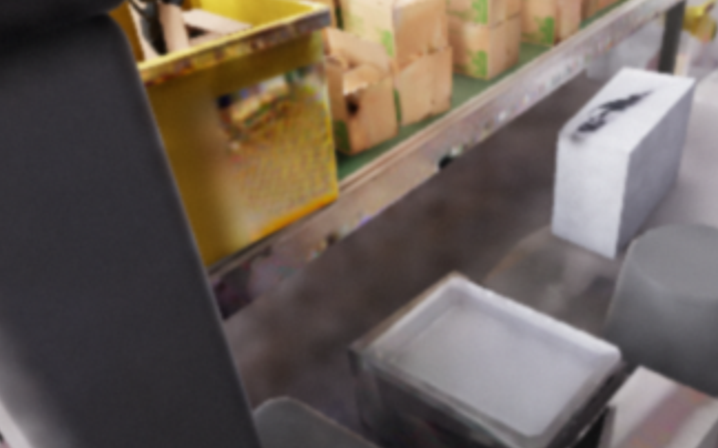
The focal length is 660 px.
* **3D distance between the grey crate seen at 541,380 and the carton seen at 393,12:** 2.2 ft
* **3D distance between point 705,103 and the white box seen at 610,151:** 3.2 ft
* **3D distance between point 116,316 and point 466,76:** 3.7 ft
